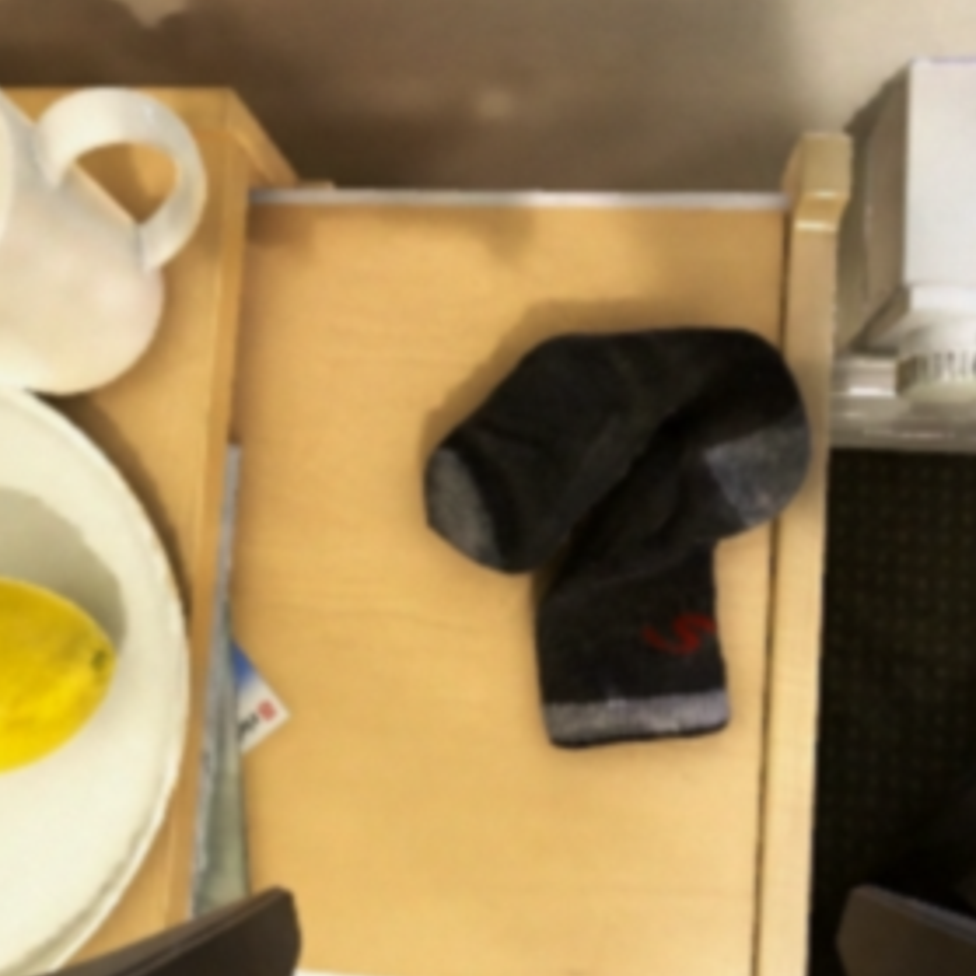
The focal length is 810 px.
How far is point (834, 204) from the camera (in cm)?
32.4
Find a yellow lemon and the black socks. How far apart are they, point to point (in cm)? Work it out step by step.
Yellow lemon: at (36, 662), depth: about 26.5 cm
Black socks: at (652, 554), depth: about 30.0 cm
Difference across the image: about 21.1 cm
Depth difference = 30.0 - 26.5 = 3.5 cm
Distance = sqrt(difference across the image^2 + depth difference^2) = sqrt(21.1^2 + 3.5^2) = 21.4 cm
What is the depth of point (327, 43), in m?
0.45
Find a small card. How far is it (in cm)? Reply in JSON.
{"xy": [257, 711], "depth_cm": 34.7}
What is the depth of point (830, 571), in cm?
98.8
